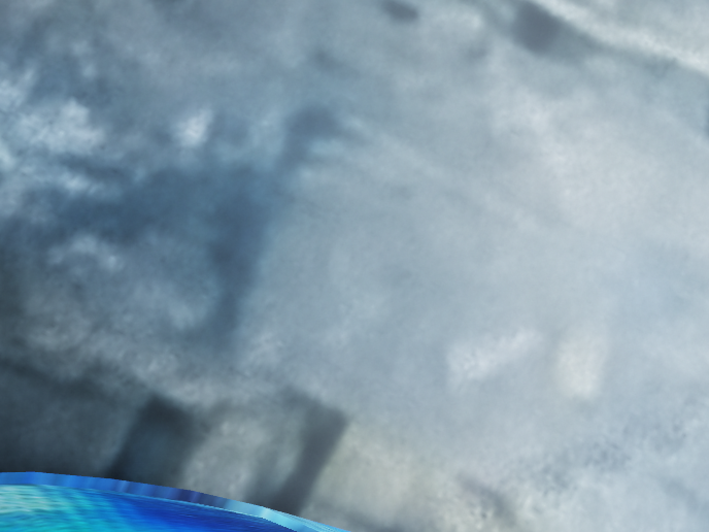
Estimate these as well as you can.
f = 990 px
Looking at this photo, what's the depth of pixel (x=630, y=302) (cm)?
15.4 cm
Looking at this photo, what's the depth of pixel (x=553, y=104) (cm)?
16.2 cm
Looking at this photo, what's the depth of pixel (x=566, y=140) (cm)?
16.0 cm
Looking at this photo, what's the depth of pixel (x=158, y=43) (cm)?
16.1 cm
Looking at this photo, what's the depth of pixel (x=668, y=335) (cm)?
15.3 cm
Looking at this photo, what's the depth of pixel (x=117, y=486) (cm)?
11.7 cm
